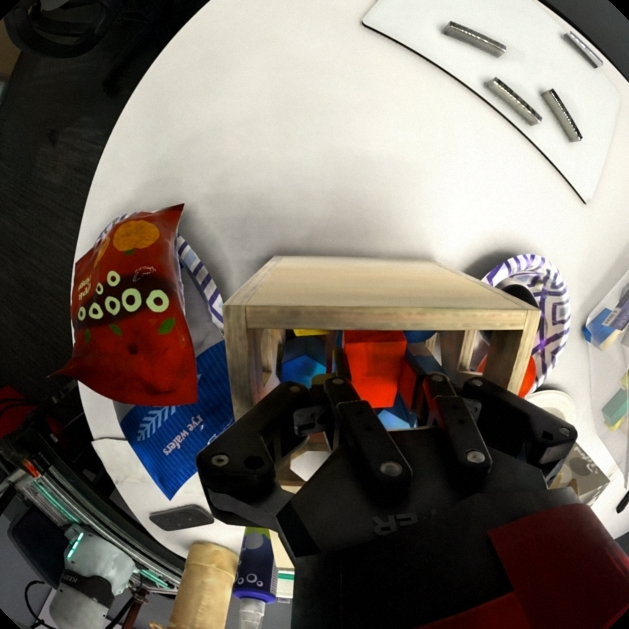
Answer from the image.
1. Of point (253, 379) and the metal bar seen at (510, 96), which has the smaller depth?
point (253, 379)
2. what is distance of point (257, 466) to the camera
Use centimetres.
7.9
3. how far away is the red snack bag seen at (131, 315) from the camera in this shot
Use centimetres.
16.5
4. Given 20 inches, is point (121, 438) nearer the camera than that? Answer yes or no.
yes
